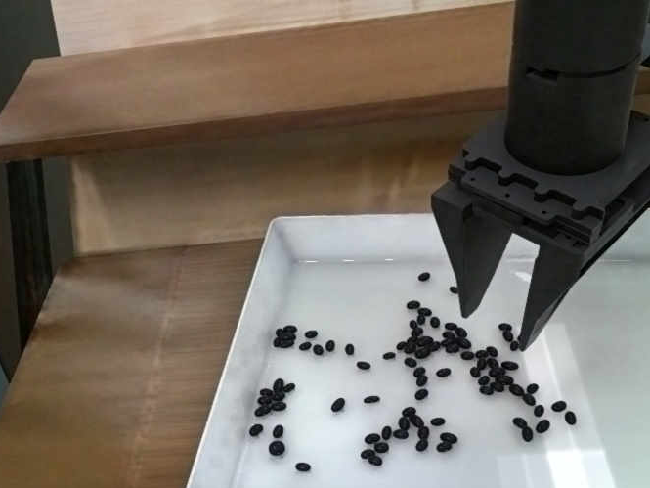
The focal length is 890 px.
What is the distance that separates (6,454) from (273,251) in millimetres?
221

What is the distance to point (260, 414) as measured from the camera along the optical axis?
53.0 centimetres

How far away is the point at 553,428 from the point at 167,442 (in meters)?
0.22

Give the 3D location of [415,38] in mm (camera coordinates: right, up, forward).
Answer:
(67, 152, 668)

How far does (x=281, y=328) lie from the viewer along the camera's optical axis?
59.6 centimetres

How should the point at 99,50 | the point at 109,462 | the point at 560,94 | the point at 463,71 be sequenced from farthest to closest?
the point at 99,50 → the point at 463,71 → the point at 109,462 → the point at 560,94

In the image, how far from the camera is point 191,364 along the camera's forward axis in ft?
1.91

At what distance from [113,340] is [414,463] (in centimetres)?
23.3

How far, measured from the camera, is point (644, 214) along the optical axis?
60.2 centimetres

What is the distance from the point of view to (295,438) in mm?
516

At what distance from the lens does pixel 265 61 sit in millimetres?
669

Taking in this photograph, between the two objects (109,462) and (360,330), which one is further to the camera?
(360,330)

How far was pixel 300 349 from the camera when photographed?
573 millimetres

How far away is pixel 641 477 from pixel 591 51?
0.22m

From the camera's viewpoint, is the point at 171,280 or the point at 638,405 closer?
the point at 638,405

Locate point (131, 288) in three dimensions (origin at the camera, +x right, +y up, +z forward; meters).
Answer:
(-0.144, -0.033, 0.656)

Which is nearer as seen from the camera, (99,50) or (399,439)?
(399,439)

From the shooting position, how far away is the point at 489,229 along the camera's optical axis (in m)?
0.48

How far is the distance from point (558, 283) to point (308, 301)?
8.70 inches

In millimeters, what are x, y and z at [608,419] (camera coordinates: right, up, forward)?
(156, -97, 503)

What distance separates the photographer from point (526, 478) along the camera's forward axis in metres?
0.48

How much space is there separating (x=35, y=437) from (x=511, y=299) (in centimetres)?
31.6

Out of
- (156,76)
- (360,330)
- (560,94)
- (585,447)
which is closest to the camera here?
(560,94)
